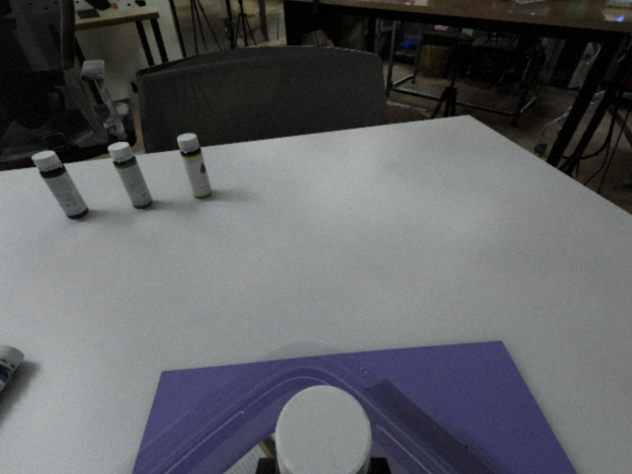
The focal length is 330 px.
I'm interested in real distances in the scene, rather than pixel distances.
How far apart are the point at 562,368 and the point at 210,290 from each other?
0.949 ft

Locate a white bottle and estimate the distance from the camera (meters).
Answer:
[195,165], 0.386 meters

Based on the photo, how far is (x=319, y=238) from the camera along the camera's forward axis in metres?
0.357

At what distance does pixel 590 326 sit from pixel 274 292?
26.4cm

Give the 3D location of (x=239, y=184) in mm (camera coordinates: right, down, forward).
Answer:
(-103, -70, 443)

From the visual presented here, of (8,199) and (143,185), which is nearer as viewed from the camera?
(143,185)

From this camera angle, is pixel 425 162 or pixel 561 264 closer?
pixel 561 264

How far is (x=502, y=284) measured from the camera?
0.305 m

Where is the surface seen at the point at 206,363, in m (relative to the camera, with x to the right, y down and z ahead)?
(-0.084, 0.096, 0.250)

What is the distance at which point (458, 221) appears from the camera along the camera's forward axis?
0.376 meters

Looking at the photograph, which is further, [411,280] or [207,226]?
[207,226]

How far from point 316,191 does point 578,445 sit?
0.332 metres

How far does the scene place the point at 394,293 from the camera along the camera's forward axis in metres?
0.299

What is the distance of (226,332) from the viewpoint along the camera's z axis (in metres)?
0.270

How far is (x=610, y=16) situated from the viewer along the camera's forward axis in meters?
0.960

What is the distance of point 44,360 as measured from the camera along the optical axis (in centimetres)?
25.4

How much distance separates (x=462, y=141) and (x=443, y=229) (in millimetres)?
241

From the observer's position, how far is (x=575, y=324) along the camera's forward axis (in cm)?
27.2
